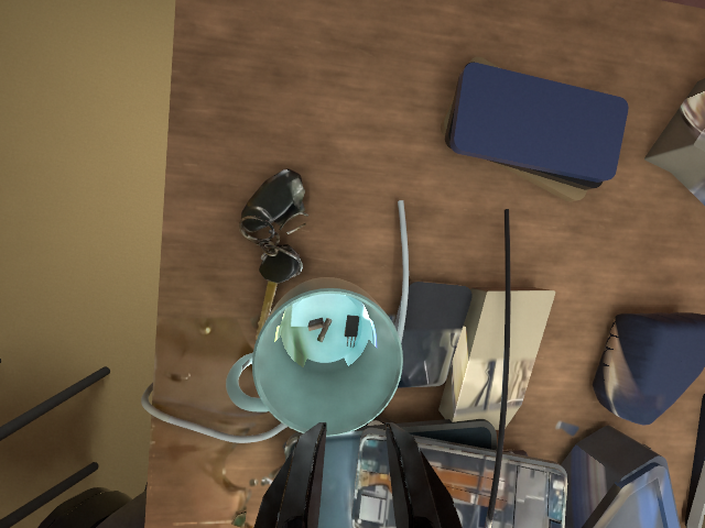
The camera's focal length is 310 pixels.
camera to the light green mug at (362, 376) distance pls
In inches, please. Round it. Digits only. 9
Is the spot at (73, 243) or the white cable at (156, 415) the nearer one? white cable at (156, 415)
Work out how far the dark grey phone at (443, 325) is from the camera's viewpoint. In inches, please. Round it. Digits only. 10
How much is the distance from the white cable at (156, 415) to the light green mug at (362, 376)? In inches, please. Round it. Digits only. 6
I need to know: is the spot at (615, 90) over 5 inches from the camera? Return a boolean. true
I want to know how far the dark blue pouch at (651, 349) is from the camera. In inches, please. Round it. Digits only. 10
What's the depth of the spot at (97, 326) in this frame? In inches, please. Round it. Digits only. 37
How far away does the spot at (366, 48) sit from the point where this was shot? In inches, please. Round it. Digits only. 10
